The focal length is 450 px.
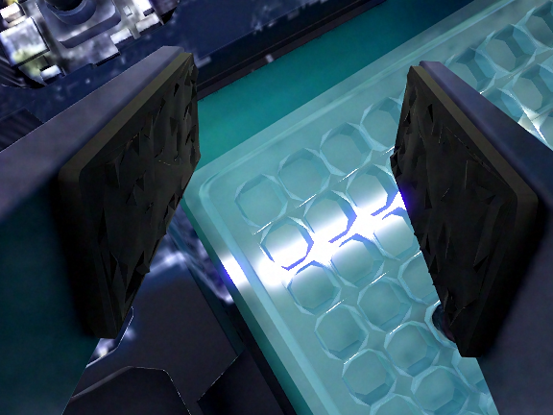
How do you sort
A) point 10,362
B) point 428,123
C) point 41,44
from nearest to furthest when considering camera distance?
point 10,362
point 428,123
point 41,44

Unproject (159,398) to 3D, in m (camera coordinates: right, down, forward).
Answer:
(-0.043, 0.070, 0.169)

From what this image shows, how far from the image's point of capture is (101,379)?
6.14 inches

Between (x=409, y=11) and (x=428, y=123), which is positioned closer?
(x=428, y=123)

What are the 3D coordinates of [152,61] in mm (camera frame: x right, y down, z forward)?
(-21, -24, 76)

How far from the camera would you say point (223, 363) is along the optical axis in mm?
154

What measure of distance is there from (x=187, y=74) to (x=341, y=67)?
11.5cm

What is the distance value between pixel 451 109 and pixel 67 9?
151mm

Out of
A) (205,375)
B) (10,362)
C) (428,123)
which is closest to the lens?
(10,362)

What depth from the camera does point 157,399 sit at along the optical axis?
0.169 m

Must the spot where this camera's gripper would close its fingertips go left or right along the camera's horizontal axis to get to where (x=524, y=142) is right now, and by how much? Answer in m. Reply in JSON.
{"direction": "right", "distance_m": 0.024}

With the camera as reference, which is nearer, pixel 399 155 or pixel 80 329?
pixel 80 329

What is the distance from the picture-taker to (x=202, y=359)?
0.155 m

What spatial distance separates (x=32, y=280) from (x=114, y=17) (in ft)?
0.518

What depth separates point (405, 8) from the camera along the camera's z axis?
185 mm

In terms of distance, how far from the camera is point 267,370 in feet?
0.562

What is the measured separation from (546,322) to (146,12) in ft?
0.574

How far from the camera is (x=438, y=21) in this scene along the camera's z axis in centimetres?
18.4

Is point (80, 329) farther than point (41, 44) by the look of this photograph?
No

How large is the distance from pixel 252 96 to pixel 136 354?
4.15 inches

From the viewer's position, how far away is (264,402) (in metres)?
0.167

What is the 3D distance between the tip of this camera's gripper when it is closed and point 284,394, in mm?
119

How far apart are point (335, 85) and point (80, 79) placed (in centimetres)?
9.6

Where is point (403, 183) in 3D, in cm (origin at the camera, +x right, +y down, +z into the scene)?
(2.4, -0.5, 8.3)

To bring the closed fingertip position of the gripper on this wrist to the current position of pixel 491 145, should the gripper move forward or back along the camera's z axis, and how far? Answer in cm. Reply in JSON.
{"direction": "back", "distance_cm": 3.9}

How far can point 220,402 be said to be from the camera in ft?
0.548

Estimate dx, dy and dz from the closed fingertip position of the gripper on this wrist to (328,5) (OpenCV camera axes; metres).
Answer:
(0.016, -0.058, 0.081)
